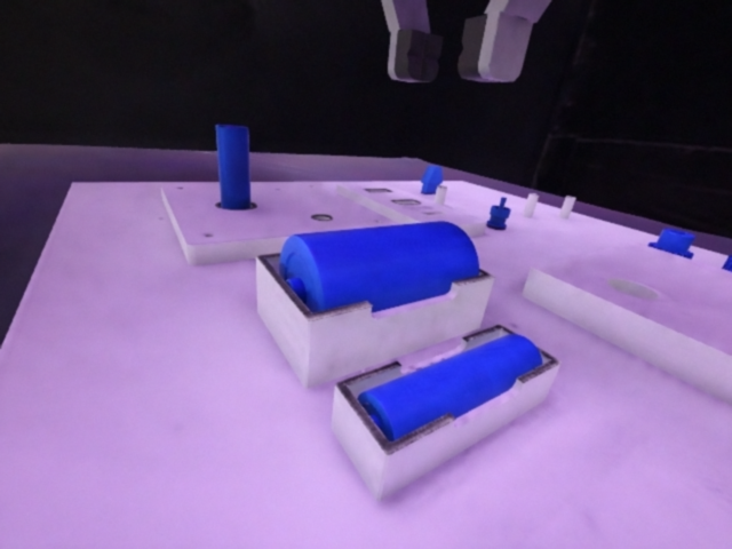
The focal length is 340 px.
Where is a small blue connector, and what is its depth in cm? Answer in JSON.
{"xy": [498, 211], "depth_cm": 23.3}
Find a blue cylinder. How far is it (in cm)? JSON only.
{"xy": [229, 141], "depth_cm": 17.1}
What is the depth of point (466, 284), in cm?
10.4
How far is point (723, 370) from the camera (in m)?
0.098
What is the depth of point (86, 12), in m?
0.765
